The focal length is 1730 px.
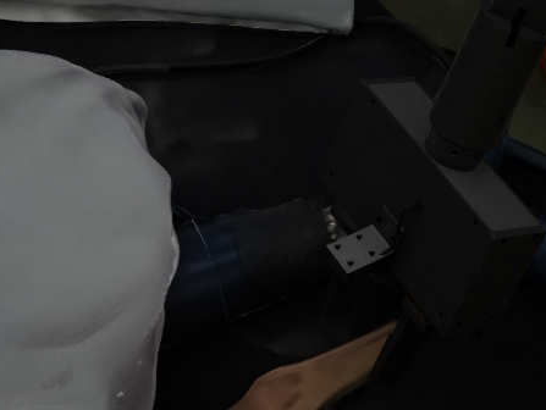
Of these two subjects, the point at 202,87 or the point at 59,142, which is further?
the point at 202,87

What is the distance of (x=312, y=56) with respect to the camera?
1421 millimetres

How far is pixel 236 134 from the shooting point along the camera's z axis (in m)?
1.364

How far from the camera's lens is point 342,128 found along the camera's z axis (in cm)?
113.6

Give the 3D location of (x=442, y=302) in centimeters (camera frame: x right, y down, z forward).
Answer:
(10.5, 6.0, 106.8)

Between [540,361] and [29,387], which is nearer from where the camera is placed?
[29,387]

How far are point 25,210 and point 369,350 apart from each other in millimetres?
255

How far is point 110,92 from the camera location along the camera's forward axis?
47.56 inches

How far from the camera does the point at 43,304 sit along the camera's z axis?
1141 mm

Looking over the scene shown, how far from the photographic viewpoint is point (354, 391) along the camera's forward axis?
1.183 meters

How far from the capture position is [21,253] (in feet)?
3.848

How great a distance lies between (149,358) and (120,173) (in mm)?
164

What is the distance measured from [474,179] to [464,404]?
7.18 inches

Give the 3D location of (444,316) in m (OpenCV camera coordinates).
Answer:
(0.106, 0.069, 1.069)

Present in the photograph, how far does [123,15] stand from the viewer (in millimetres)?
1467

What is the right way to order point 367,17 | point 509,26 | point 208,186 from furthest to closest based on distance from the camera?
point 367,17
point 208,186
point 509,26

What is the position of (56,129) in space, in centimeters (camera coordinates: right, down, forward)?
(-15.1, -5.2, 120.7)

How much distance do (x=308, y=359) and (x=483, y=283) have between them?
18.3 centimetres

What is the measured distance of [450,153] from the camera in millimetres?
1062

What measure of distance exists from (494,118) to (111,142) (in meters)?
0.288

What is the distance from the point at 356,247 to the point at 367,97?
0.097 metres

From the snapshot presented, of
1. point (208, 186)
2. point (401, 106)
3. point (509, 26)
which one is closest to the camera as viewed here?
point (509, 26)

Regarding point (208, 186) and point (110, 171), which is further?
point (208, 186)
